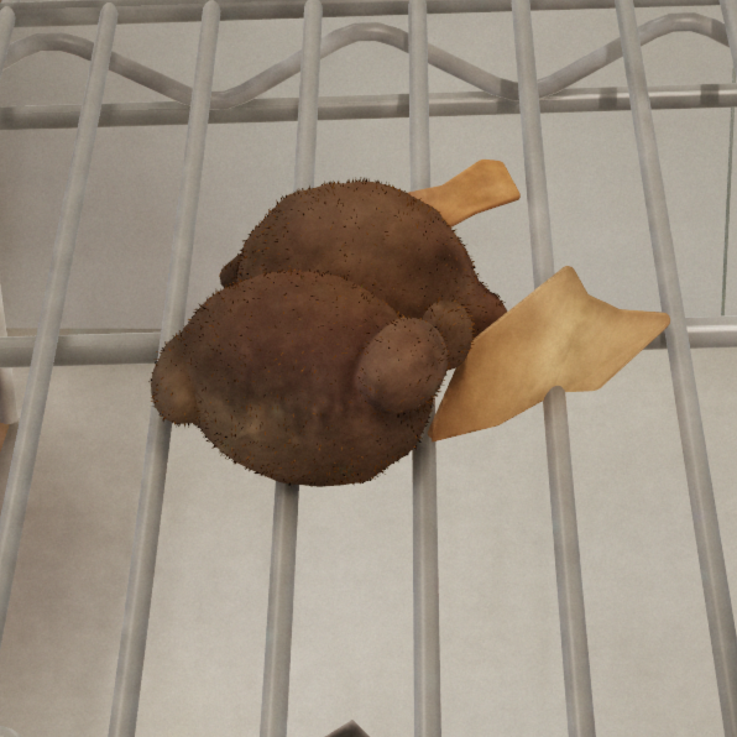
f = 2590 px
does the camera sit more than 200 mm from the brown plush toy at <261, 357>
[A] Yes [B] No
=> A
does the camera sit more than 700 mm from pixel <636, 84>
[A] No [B] Yes
=> A
does the camera sit more than 900 mm from pixel <43, 121>
[A] No [B] Yes
=> A
